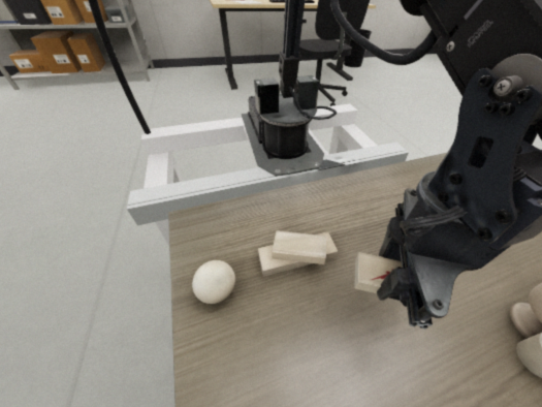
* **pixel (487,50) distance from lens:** 80 mm
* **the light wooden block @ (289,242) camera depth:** 272 mm
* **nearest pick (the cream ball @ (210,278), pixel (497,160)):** Pixel (497,160)
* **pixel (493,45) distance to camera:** 78 mm
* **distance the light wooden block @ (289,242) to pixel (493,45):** 228 mm
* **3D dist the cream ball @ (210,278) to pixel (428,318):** 179 mm
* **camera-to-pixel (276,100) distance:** 378 mm
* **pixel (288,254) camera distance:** 264 mm
